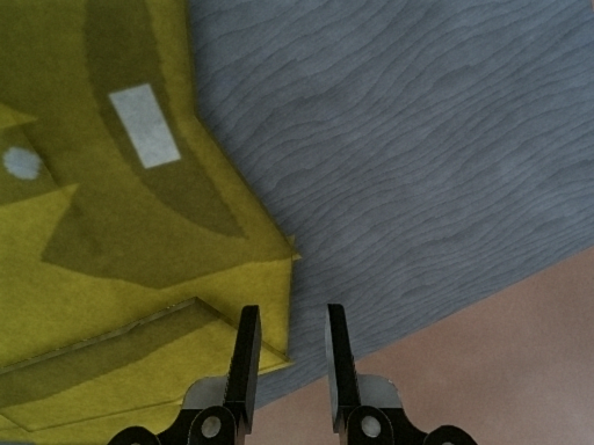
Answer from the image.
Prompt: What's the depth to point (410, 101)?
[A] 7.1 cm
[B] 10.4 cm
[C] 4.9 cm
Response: [B]

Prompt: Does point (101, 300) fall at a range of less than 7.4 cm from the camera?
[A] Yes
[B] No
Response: [B]

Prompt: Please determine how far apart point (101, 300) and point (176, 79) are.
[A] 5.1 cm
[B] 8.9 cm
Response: [B]

